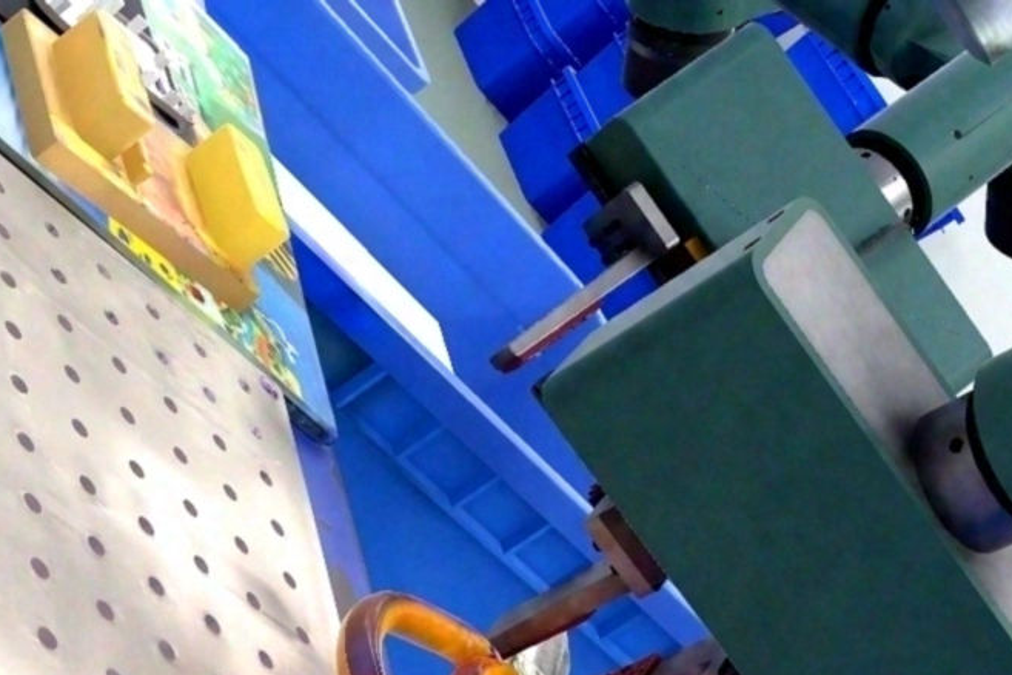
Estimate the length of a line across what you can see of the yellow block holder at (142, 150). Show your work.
Physical span ≈ 12.1 cm
Opposite edges: (0, 27), (264, 255)
Span in pixels = √((264 − 0)² + (255 − 27)²) = 349 px
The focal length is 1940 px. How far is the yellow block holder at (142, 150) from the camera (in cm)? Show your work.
Distance = focal length × physical span ÷ span in pixels = 1940 × 12.1 ÷ 349 = 67.3 cm
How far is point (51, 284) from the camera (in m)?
0.597
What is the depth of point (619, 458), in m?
0.483
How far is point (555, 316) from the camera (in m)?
0.657
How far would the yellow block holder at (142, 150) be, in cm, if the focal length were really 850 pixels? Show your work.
Distance = focal length × physical span ÷ span in pixels = 850 × 12.1 ÷ 349 = 29.5 cm
